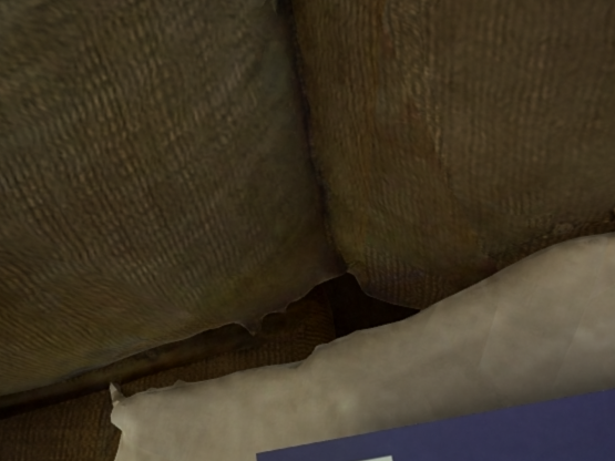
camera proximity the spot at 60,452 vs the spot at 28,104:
The spot at 28,104.
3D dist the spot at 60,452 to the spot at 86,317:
14.2 cm.
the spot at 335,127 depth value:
28.4 cm.
